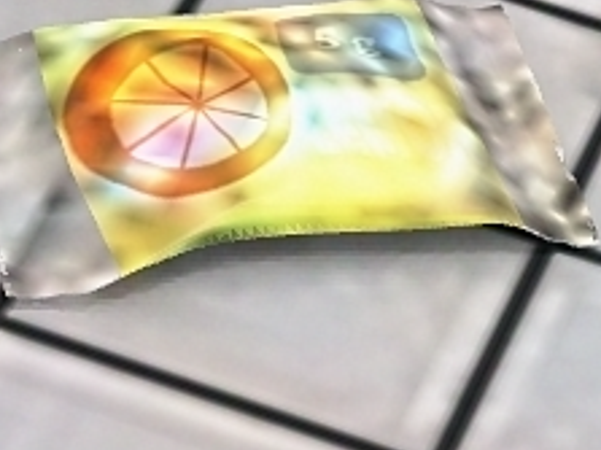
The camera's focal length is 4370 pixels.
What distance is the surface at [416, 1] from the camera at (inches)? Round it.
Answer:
19 inches
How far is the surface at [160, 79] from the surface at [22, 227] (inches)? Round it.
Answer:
1 inch
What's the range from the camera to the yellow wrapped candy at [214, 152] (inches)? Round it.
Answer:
18 inches
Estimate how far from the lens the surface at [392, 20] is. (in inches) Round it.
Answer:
19 inches
